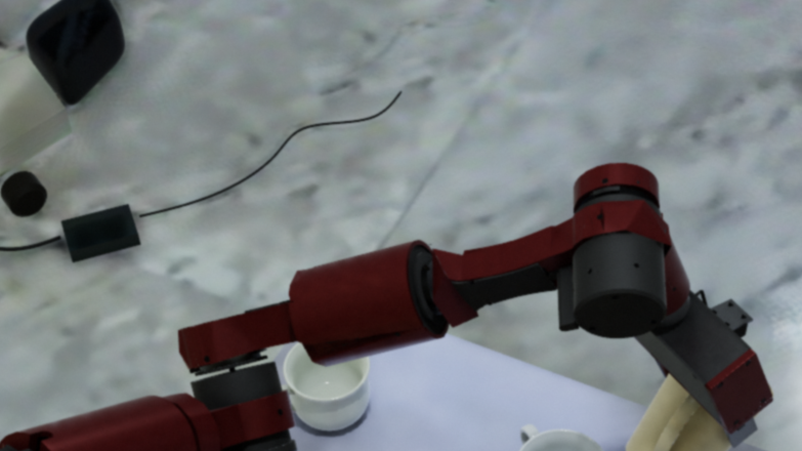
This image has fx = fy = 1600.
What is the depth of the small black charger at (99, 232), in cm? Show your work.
Actual span ≈ 12.1 cm
Endpoints: (66, 241), (135, 223)
Apparent span = sqrt((135 - 66)^2 + (241 - 223)^2) = 71 px
Distance = focal length * actual span / apparent span = 1600 * 12.1 / 71 = 272.7 cm
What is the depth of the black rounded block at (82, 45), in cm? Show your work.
Actual span ≈ 16.4 cm
Endpoints: (52, 5), (105, 75)
Apparent span = sqrt((105 - 52)^2 + (75 - 5)^2) = 88 px
Distance = focal length * actual span / apparent span = 1600 * 16.4 / 88 = 298.2 cm
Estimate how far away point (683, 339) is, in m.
1.174
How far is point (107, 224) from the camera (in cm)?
277.4
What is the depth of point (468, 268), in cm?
109.5
